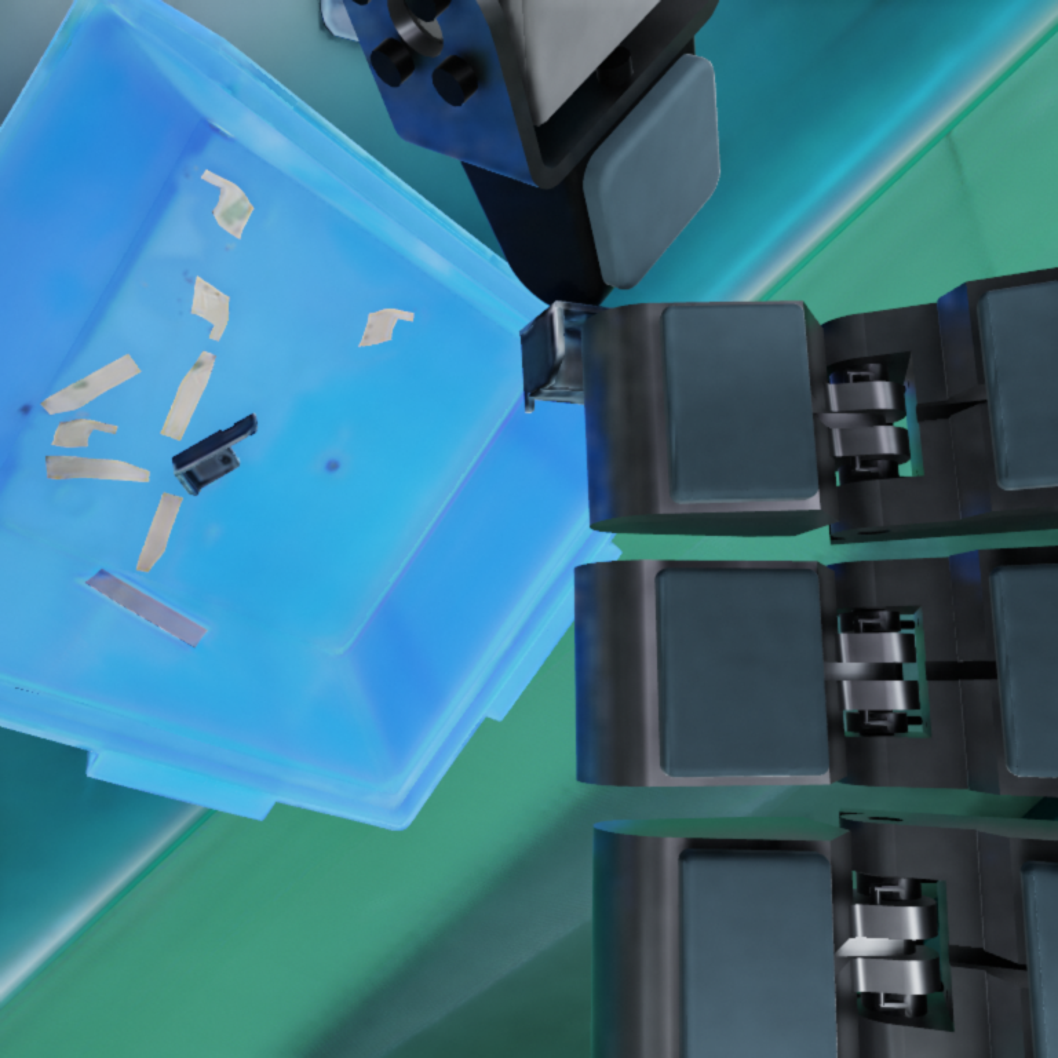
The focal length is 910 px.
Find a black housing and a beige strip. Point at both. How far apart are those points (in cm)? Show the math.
Black housing: at (196, 467), depth ≈ 21.8 cm
Beige strip: at (124, 367), depth ≈ 20.5 cm
Difference in the image plane ≈ 2.4 cm
Depth difference = 21.8 − 20.5 = 1.3 cm
Total distance = √(difference in the image plane² + depth difference²) = √(2.4² + 1.3²) = 2.7 cm
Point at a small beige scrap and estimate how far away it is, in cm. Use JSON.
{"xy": [81, 431], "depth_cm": 20.7}
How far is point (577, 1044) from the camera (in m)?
0.44
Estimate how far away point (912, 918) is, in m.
0.10
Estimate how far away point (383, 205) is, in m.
0.16
